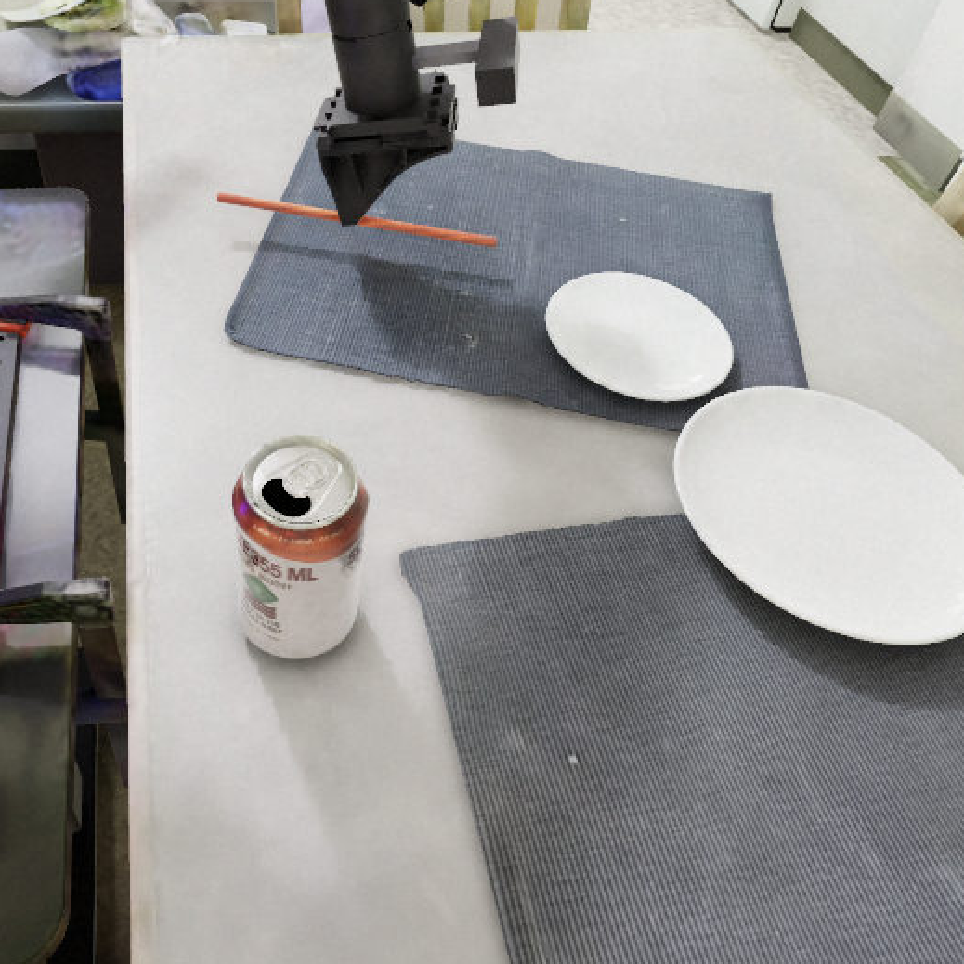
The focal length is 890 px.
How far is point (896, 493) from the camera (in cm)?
58.6
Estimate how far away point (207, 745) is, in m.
0.451
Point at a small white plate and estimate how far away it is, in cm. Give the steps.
Position in the image: (586, 324)
Endpoints: (547, 306), (731, 367)
Size in the image = √((731 - 547)² + (367 - 306)²) = 194 px
Physical size ≈ 13.9 cm
Distance from the camera = focal length · physical size / size in the image = 890 · 13.9 / 194 = 63.8 cm
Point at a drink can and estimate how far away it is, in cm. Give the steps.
Position in the image: (309, 485)
Endpoints: (236, 546), (363, 546)
Size in the image = 363 - 236 = 127 px
Physical size ≈ 6.2 cm
Distance from the camera = focal length · physical size / size in the image = 890 · 6.2 / 127 = 43.4 cm
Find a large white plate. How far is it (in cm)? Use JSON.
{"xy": [907, 576], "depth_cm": 53.9}
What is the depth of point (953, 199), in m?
0.868
